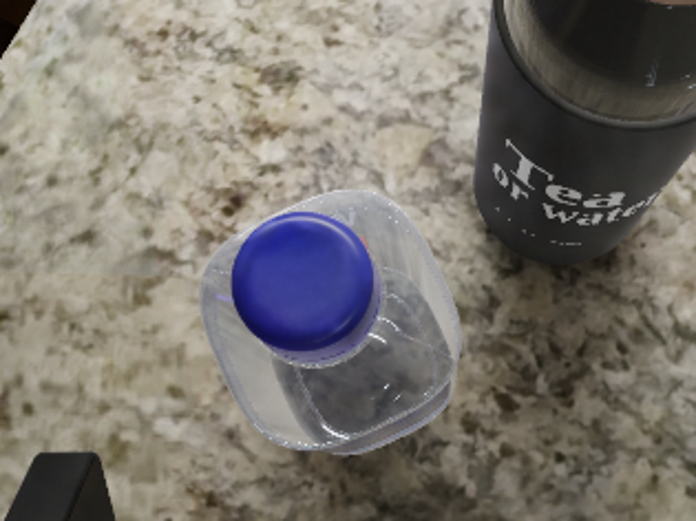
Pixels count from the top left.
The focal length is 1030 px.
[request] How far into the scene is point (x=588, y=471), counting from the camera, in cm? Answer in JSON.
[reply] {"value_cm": 37.9}
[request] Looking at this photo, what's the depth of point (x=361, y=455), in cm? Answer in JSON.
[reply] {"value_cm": 38.8}
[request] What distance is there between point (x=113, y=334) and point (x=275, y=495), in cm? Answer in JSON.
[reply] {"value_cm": 8.8}
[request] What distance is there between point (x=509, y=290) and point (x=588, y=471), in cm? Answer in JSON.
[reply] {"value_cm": 7.5}
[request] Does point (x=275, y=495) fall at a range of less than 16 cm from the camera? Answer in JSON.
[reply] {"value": false}
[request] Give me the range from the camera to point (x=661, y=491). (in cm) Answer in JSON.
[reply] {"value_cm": 37.5}
